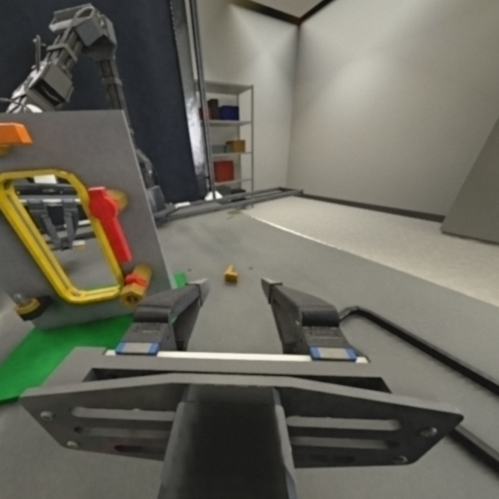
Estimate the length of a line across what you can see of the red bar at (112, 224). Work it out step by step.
True size ≈ 6.8 cm
Opposite edges: (92, 188), (131, 257)
Size in the image = sqrt((131 - 92)^2 + (257 - 188)^2) = 79 px
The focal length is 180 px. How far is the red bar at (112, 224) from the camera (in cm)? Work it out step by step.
Depth = focal length * true size / size in the image = 180 * 6.8 / 79 = 15.5 cm
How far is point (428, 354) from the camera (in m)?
0.19
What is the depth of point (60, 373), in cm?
7.6
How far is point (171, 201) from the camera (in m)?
0.83
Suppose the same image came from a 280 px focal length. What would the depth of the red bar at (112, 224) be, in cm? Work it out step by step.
Depth = focal length * true size / size in the image = 280 * 6.8 / 79 = 24.1 cm
